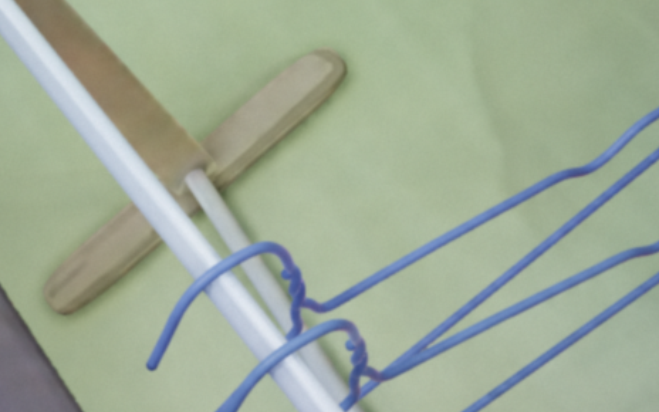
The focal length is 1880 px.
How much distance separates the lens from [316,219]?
113.3 cm

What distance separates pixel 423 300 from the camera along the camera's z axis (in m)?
1.100

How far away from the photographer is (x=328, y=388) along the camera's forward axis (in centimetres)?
107.1

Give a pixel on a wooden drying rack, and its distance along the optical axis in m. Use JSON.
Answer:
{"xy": [124, 240], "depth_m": 1.154}

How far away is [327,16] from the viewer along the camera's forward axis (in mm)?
1166

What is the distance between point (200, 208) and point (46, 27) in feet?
0.838

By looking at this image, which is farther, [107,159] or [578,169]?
[578,169]

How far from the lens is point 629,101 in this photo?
1095 millimetres

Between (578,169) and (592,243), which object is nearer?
(578,169)

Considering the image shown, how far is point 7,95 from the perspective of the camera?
1.217 metres

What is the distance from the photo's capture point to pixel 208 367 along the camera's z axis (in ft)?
3.700

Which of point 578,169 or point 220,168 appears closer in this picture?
point 578,169

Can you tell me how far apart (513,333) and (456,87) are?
0.510 feet

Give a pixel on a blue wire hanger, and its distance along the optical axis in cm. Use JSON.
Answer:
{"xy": [198, 286], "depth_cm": 63.6}

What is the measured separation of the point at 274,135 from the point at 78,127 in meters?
0.477

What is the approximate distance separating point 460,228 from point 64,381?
0.461 metres

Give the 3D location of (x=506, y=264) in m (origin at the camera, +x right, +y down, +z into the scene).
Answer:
(0.103, 0.034, 1.091)

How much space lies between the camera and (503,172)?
3.630 ft

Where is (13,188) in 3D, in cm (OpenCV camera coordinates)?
(-20.1, -1.1, 119.8)
